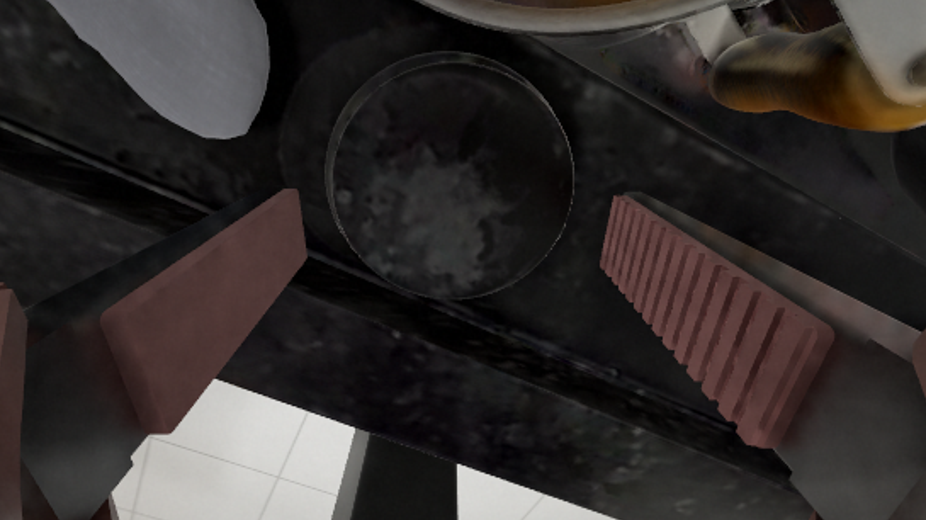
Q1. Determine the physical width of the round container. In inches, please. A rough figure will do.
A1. 3

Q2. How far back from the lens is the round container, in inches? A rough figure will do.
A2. 4

